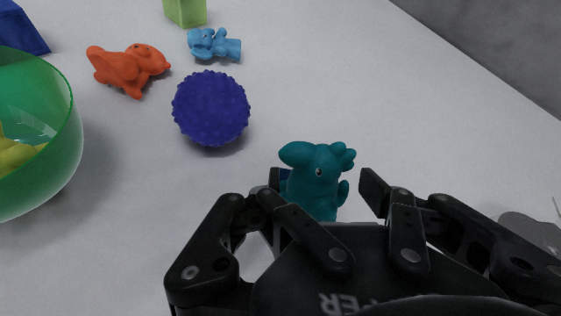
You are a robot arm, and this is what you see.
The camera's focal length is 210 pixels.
According to the wrist camera, the orange toy at (129,75) sits relative to the claw's center line at 8 cm up.
The camera is separated from the purple ball at (204,113) by 20 cm.
The gripper's remaining advance to be level with the light blue doll at (207,46) is 22 cm.
The lateral shift required before the jaws line up with the purple ball at (204,113) is 10 cm left.
For the fingers to line up with the orange toy at (129,75), the hand should shift 21 cm left.
